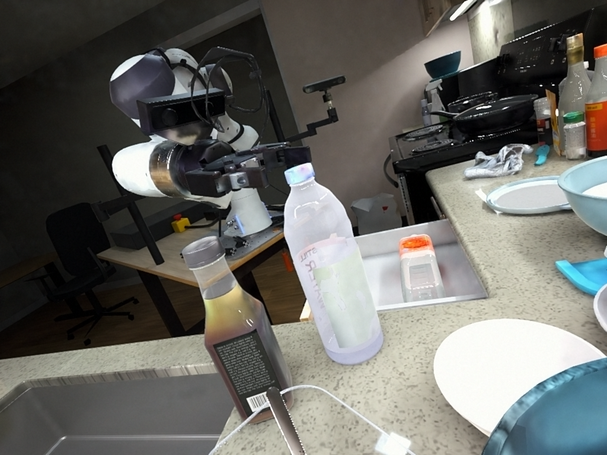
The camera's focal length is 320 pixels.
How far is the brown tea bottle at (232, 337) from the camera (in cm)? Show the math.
Actual size: about 7.5 cm
Edges: (206, 349), (269, 322)
Size in pixels = sqrt((269 - 206)^2 + (349 - 322)^2) = 69 px
Depth = focal length * actual size / size in pixels = 320 * 7.5 / 69 = 34.8 cm
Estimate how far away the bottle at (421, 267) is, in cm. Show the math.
Actual size: about 7.5 cm
Edges: (400, 270), (437, 265)
Size in pixels = sqrt((437 - 400)^2 + (270 - 265)^2) = 37 px
Depth = focal length * actual size / size in pixels = 320 * 7.5 / 37 = 64.9 cm
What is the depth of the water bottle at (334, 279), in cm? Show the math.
Actual size: about 23.5 cm
Edges: (301, 181), (362, 362)
Size in pixels = sqrt((362 - 301)^2 + (362 - 181)^2) = 191 px
Depth = focal length * actual size / size in pixels = 320 * 23.5 / 191 = 39.4 cm
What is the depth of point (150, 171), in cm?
46.0
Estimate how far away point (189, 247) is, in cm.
33.1
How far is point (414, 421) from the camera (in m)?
0.315
